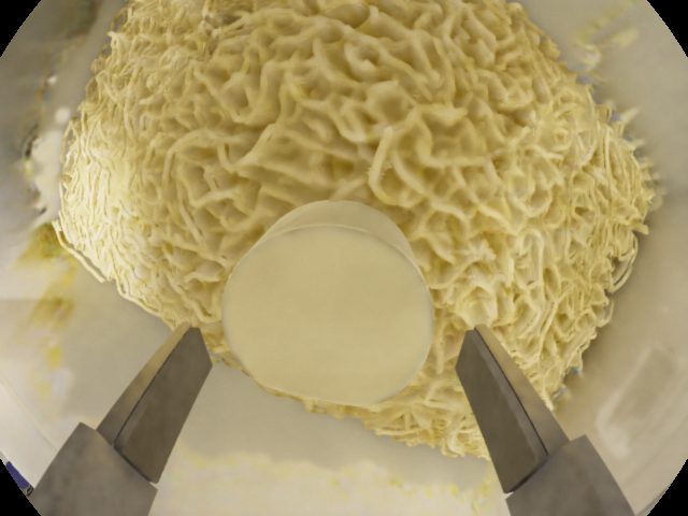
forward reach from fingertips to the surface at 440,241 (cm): 5
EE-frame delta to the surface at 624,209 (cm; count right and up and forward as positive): +20, +5, +6
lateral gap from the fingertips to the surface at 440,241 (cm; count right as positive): +5
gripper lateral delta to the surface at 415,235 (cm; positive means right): +3
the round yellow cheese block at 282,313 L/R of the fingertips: left
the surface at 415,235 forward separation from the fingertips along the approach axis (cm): 4
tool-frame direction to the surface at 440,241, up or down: up
